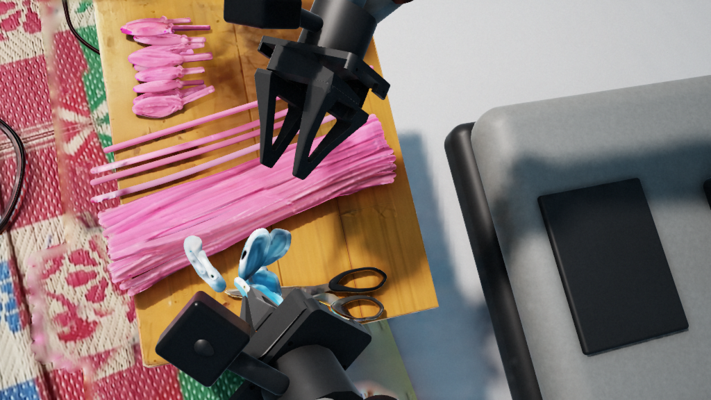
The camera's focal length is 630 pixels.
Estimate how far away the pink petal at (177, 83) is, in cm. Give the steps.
True size ≈ 7.2 cm
Endpoints: (133, 88), (204, 81)
Apparent size = √((204 − 133)² + (88 − 81)²) = 71 px
Distance from the camera = focal length × true size ÷ apparent size = 630 × 7.2 ÷ 71 = 63.9 cm
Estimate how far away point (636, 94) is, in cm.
87.1
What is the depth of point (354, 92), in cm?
51.1
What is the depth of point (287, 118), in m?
0.56
